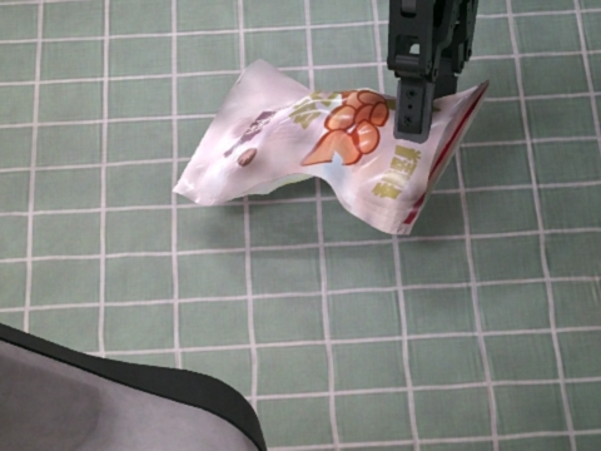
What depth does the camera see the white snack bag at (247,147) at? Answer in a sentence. The white snack bag at (247,147) lies at roughly 1.35 m from the camera.
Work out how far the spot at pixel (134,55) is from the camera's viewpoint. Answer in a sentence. From the lens, the spot at pixel (134,55) is about 1.50 m away.
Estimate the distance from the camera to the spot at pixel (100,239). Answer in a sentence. The spot at pixel (100,239) is at a depth of 1.40 m.
